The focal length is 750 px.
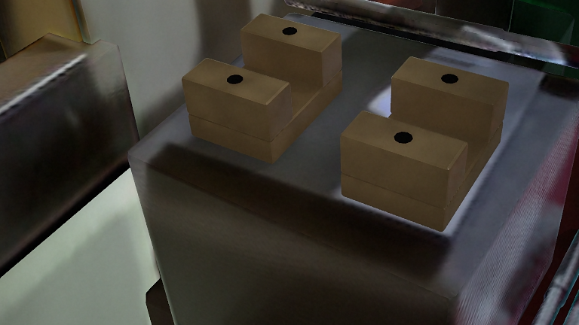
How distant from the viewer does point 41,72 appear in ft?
0.805

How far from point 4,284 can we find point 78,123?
6.1 centimetres

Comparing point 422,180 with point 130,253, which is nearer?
point 422,180

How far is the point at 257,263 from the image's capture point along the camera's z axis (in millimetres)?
231

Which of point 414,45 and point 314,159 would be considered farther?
point 414,45

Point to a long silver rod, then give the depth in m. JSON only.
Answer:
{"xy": [474, 39], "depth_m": 0.280}

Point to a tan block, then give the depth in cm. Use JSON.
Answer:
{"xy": [439, 122], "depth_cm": 22.3}

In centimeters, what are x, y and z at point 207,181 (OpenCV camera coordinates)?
(-2.5, 0.6, 22.7)

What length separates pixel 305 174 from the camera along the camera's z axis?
0.226 m

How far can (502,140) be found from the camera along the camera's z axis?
0.766 feet

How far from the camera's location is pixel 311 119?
0.244 meters

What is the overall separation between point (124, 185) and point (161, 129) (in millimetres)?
55

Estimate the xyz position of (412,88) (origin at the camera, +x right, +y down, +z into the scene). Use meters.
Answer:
(0.036, -0.022, 0.221)

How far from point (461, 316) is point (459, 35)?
0.123 meters

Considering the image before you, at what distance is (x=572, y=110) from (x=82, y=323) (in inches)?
7.86

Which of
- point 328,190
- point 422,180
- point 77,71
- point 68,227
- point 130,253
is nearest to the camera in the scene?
point 422,180

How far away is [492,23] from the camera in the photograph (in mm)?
327

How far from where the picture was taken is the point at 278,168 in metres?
0.229

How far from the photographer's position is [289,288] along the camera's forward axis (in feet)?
0.750
